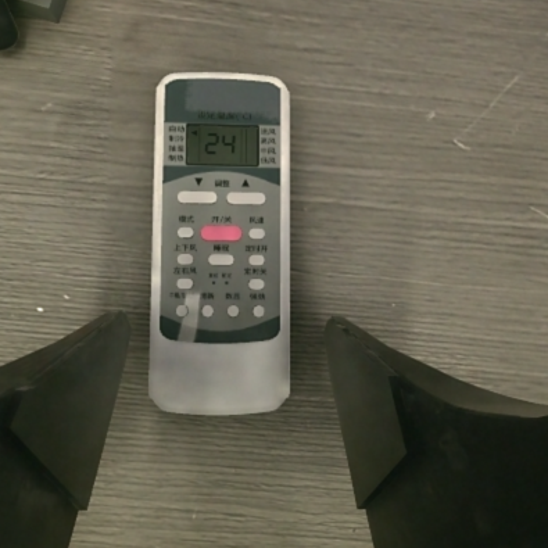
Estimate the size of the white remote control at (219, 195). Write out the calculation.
True size ≈ 13.2 cm
Edge pixels: (219, 72), (219, 414)
Apparent size = 414 − 72 = 342 px
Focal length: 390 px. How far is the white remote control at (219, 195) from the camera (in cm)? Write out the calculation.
Distance = focal length × true size / apparent size = 390 × 13.2 / 342 = 15.1 cm
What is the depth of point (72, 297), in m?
0.161
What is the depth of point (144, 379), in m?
0.160
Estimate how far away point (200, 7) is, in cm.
17.1
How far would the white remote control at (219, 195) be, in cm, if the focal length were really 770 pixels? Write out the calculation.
Distance = focal length × true size / apparent size = 770 × 13.2 / 342 = 29.7 cm
